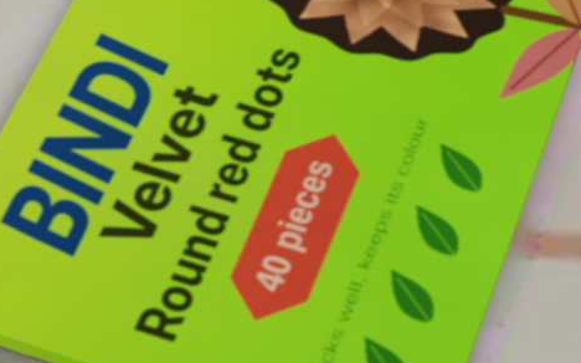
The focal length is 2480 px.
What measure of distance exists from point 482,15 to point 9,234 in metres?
0.087

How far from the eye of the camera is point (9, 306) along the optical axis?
36.5cm

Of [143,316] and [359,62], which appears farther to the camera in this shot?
[359,62]

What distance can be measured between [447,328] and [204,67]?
0.061m

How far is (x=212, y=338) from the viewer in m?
0.363

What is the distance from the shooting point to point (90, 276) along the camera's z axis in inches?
14.51

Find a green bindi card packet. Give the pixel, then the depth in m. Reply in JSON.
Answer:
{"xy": [230, 225], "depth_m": 0.376}

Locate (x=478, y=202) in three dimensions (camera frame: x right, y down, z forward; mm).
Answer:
(29, 3, 381)

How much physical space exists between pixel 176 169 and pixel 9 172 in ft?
0.084

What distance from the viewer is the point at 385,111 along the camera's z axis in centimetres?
39.1

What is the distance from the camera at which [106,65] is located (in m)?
0.394

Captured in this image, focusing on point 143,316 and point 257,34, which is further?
point 257,34

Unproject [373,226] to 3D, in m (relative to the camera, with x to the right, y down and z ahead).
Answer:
(0.013, 0.007, 0.377)

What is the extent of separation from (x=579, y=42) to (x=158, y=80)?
6.8 cm

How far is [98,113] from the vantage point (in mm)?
388

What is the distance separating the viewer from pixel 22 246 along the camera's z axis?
0.371 metres

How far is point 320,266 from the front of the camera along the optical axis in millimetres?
372
